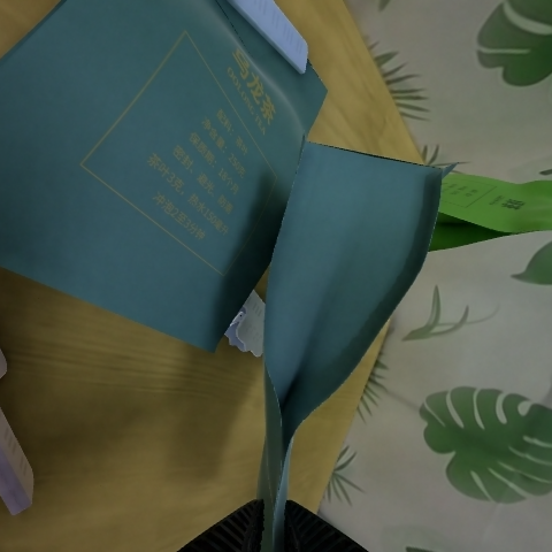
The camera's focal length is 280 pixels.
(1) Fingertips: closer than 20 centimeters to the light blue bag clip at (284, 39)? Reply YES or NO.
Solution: NO.
